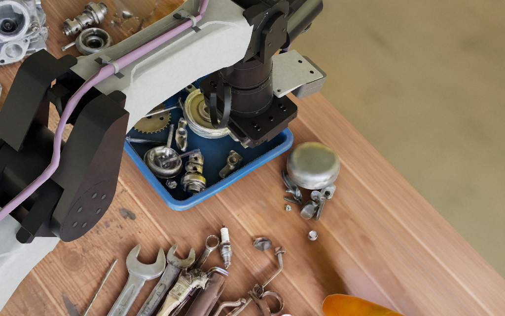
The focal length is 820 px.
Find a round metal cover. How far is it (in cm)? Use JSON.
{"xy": [314, 170], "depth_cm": 100.7}
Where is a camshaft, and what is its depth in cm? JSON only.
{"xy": [195, 180], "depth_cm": 98.7}
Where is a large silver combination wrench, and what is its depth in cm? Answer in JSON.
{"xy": [126, 296], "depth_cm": 92.0}
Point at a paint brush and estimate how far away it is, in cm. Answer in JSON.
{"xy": [179, 294], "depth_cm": 91.5}
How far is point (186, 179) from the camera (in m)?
0.985
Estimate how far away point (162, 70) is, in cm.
66.3
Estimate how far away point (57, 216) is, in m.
0.627
